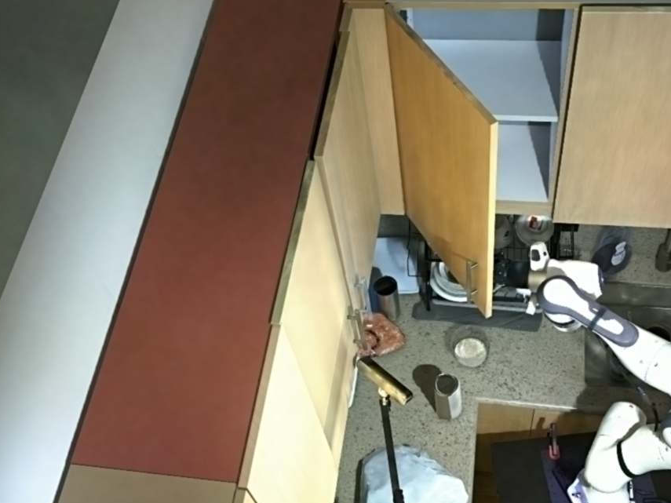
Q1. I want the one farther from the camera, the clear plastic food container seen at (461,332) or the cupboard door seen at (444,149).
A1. The clear plastic food container.

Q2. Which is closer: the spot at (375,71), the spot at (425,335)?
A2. The spot at (375,71).

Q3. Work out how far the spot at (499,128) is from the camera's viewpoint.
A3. 2.60 meters.

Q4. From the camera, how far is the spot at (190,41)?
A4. 1.88 meters.

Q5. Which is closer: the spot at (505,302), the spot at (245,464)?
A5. The spot at (245,464).

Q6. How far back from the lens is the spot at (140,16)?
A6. 1.62 meters.

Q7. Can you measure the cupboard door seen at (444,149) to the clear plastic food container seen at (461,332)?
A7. 1.06 meters.

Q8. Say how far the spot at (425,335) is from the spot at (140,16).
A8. 1.68 meters.

